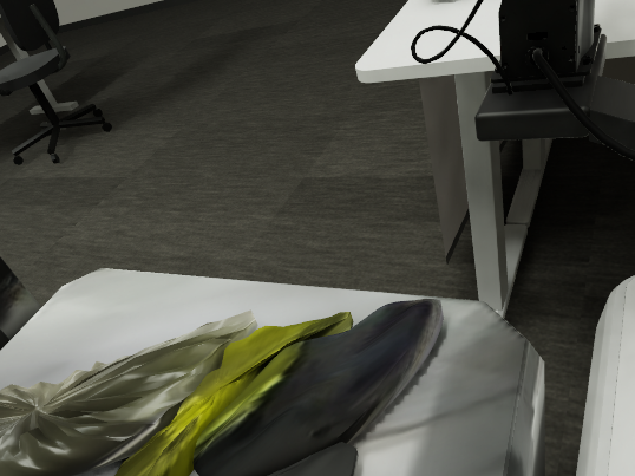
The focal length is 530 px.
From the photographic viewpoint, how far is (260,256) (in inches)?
69.09

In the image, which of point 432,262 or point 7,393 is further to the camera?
point 432,262

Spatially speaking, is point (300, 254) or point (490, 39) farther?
point (300, 254)

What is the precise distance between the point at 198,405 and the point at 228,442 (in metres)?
0.07

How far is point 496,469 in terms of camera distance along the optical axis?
1.480 ft

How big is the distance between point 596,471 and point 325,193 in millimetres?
1581

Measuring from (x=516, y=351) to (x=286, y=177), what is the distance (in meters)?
1.66

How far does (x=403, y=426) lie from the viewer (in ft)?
1.65

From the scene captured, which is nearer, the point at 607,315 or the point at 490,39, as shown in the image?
the point at 607,315

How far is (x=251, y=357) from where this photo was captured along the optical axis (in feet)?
1.89

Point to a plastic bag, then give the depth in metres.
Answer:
(97, 410), 0.560 metres

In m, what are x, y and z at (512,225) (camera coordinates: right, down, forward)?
(0.534, -0.033, 1.509)

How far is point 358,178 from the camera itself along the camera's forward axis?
1.98m

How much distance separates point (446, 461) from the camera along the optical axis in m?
0.47

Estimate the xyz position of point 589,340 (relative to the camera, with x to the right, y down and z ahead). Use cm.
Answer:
(58.8, 22.5, 118.8)

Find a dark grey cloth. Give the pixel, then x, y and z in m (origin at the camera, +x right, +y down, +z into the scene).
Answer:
[385, 344], at (0.067, 0.106, 0.529)

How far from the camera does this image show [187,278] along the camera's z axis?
2.590 feet

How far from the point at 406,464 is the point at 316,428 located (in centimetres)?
8.6

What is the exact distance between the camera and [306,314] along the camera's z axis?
660 millimetres
